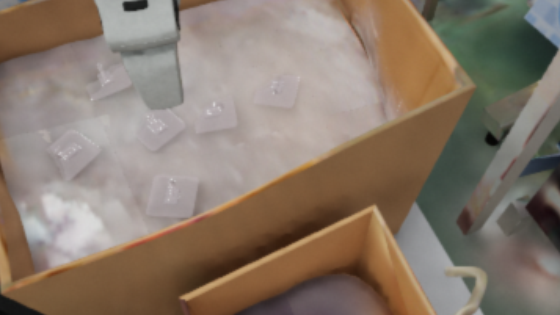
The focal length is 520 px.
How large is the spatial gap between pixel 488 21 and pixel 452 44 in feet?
0.62

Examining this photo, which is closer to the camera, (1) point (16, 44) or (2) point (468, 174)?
(1) point (16, 44)

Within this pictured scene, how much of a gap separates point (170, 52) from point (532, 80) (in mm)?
1561

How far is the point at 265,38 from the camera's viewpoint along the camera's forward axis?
79.1 cm

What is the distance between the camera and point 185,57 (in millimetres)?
775

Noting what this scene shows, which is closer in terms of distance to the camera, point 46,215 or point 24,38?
point 46,215

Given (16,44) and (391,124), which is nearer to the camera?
(391,124)

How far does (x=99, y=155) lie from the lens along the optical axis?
0.69 meters

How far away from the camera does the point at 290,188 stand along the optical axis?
1.889 feet

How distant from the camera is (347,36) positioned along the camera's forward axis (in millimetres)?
830

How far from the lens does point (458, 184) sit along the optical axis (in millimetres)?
1524

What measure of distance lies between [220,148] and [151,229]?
0.15 meters

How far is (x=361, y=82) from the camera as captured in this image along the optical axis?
0.81 meters

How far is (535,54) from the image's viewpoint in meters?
1.78

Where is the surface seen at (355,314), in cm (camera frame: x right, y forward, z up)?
(9.5, 64.4, -19.9)

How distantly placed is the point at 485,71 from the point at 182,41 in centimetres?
128.8

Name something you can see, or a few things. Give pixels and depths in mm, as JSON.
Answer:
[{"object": "translucent plastic clip", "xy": [220, 108], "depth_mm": 729}]

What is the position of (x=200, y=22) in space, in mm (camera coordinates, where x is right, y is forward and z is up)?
(-119, 801, 202)
